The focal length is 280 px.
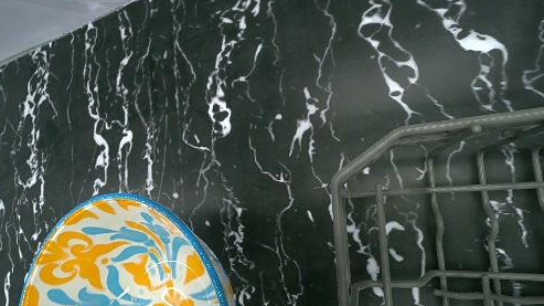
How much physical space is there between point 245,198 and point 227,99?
0.103m

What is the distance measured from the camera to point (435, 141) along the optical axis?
0.169m

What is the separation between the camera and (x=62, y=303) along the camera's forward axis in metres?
0.135

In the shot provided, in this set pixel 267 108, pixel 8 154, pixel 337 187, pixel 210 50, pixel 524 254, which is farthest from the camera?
pixel 8 154

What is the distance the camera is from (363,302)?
0.223 meters

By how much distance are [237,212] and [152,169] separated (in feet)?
0.380

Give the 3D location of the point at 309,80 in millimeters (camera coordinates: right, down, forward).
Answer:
(33, -66, 266)

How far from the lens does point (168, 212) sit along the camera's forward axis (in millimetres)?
108

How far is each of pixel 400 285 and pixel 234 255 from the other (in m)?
0.141

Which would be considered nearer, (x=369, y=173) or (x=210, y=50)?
(x=369, y=173)

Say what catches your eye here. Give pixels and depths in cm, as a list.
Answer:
- dark wire dish rack [465,130]: 14.2 cm

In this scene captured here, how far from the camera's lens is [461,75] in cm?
23.1

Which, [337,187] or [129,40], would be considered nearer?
[337,187]

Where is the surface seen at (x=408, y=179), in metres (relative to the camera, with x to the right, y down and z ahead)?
(0.105, 0.021, 0.229)

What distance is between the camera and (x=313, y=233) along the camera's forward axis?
242mm

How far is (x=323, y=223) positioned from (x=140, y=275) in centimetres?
14.9

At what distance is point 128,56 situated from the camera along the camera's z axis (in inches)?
13.45

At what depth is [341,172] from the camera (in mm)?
147
